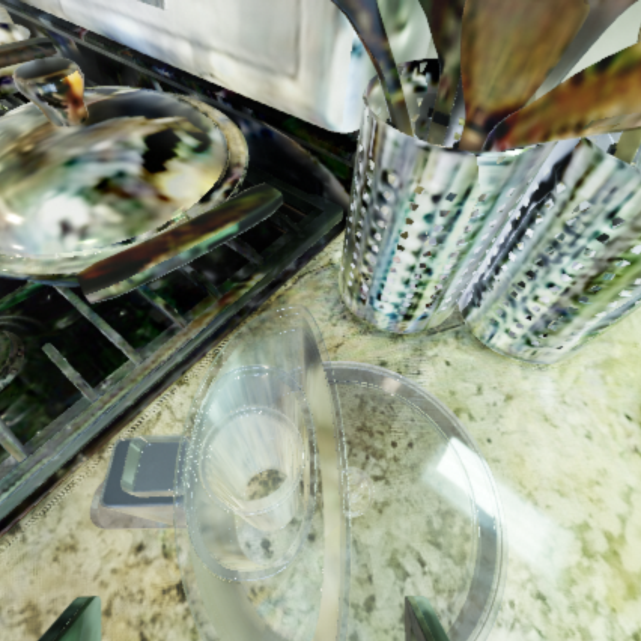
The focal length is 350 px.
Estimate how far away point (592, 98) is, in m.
0.164
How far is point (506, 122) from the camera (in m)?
0.197
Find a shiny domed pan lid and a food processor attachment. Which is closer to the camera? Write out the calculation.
Shiny domed pan lid: pixel (83, 205), depth ≈ 25.5 cm
Food processor attachment: pixel (233, 455), depth ≈ 17.3 cm
Comparison: 17.3 < 25.5
Closer to the camera: food processor attachment
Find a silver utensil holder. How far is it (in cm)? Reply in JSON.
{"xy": [512, 176], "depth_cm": 19.9}
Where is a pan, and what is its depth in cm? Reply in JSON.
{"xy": [167, 244], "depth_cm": 21.4}
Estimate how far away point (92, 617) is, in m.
0.097
